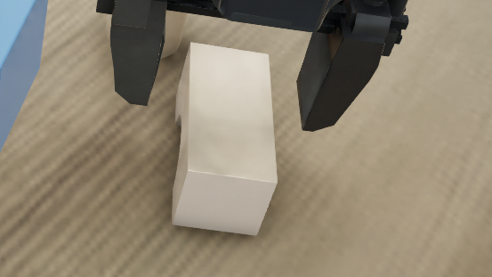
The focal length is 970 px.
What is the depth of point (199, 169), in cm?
30.9
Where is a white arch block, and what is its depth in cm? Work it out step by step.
Pixel: (228, 101)
Opposite edges: (223, 231), (229, 48)
Apparent span = sqrt((229 - 223)^2 + (231 - 48)^2) = 183 px
Physical span ≈ 6.7 cm
Depth = focal length * physical span / apparent span = 970 * 6.7 / 183 = 35.5 cm
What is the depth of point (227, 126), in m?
0.326
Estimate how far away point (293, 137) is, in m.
0.370
